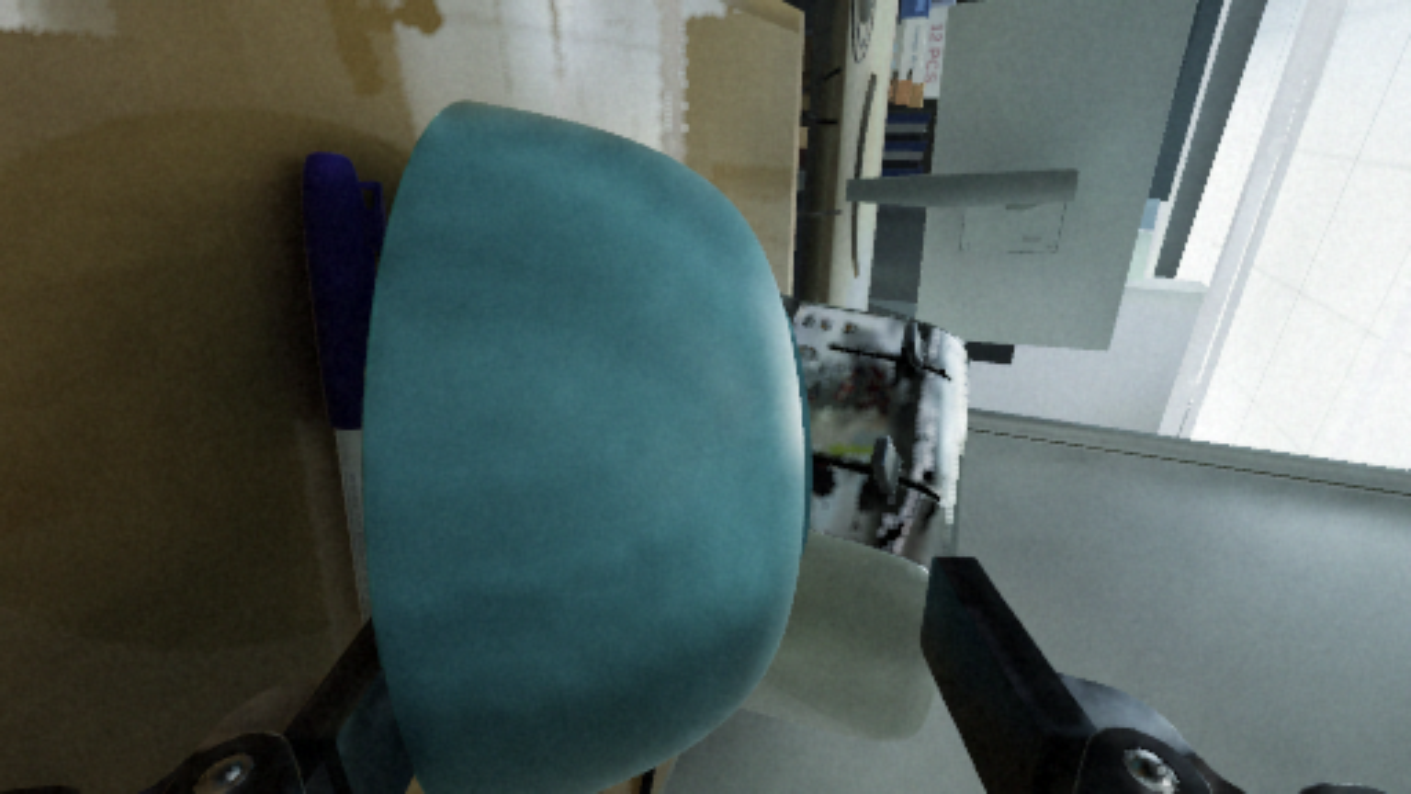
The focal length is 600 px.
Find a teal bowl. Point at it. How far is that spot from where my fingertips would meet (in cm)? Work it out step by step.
Where the fingertips would meet: pixel (697, 556), depth ≈ 12.3 cm
Teal bowl: pixel (558, 580), depth ≈ 8.6 cm
Forward = object depth - fingertip depth = 8.6 - 12.3 = -3.7 cm
Right of the fingertips ≈ -2.0 cm
Down from the fingertips ≈ -0.6 cm
Distance = sqrt(forward^2 + right^2 + down^2) = sqrt((-3.7)^2 + (-2.0)^2 + (-0.6)^2) = 4.2 cm
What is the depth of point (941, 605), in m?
0.10
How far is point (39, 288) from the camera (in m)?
0.10
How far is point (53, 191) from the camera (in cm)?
10.0
